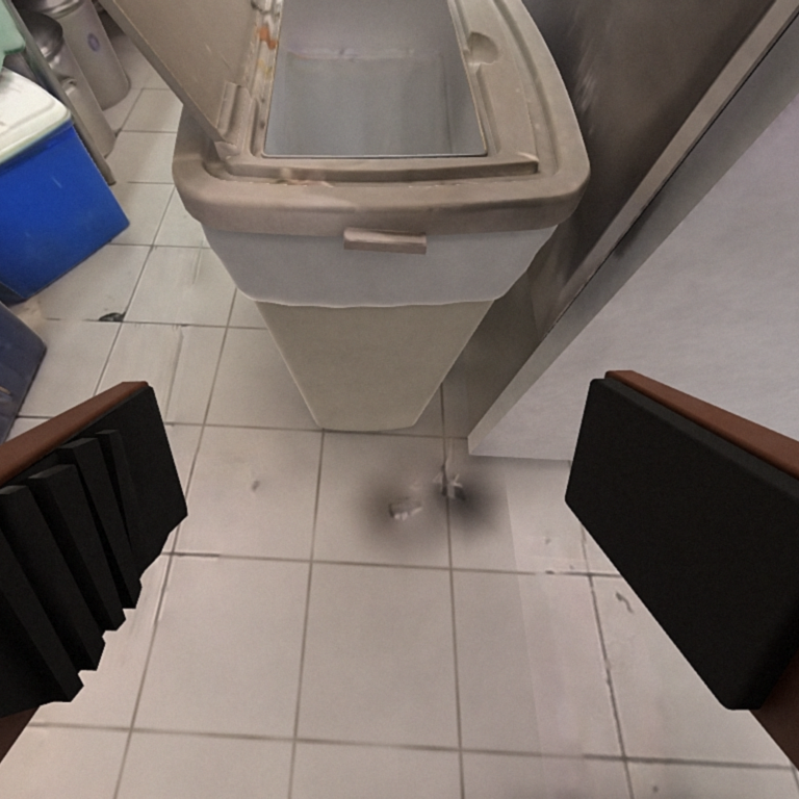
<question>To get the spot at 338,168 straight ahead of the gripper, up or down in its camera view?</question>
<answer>up</answer>
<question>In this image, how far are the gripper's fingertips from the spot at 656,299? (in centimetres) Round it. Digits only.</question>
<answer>42</answer>
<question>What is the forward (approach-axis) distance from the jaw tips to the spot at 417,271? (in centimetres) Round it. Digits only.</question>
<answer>35</answer>
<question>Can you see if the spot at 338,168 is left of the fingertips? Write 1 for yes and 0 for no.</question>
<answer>1</answer>
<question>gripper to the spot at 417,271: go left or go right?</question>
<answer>right</answer>
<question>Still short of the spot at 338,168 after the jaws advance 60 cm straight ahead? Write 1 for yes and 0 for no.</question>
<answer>0</answer>
